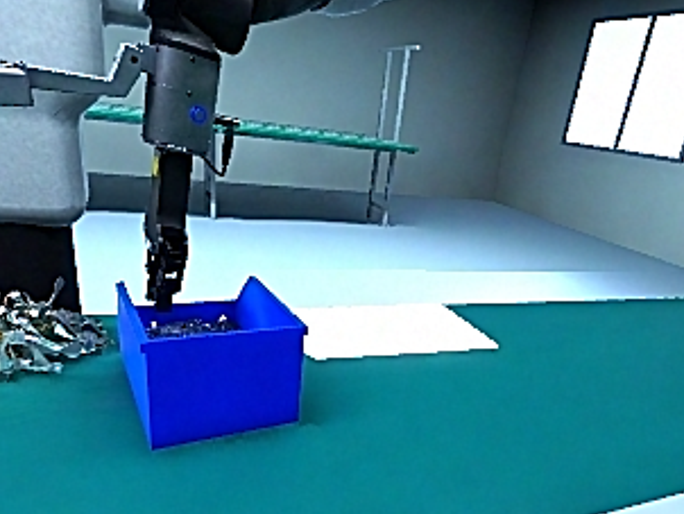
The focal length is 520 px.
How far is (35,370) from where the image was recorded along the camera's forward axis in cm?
49.6

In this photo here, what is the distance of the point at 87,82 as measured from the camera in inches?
17.72

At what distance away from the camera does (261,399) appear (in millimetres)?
433

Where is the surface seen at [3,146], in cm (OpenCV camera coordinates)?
(-42.0, -12.3, 73.1)

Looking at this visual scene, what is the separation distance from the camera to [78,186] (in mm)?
786

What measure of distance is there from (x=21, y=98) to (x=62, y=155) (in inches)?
14.01

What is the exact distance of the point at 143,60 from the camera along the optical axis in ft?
1.525

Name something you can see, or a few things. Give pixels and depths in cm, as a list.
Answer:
- white sheet [361, 340]: 64.3 cm
- blue bin [173, 383]: 39.4 cm

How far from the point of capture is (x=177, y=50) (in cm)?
46.3

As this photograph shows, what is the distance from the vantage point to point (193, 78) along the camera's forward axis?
0.470 metres

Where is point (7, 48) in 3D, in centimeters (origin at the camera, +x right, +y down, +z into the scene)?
(-38.0, -22.4, 69.4)

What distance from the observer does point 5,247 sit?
772 mm
